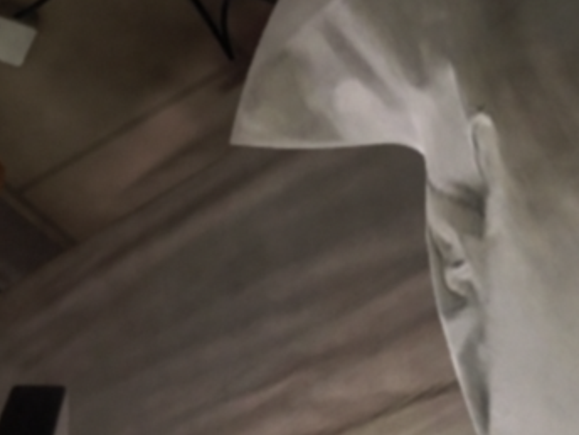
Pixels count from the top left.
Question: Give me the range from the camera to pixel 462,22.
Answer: Approx. 422mm

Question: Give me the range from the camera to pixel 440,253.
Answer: Approx. 436mm

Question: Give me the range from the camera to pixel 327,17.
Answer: Approx. 505mm

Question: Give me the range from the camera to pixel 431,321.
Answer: Approx. 599mm

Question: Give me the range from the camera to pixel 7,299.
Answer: Approx. 873mm

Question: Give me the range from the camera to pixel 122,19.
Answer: Approx. 1125mm

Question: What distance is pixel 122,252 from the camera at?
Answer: Approx. 812mm

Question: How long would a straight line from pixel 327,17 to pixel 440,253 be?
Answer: Approx. 125mm

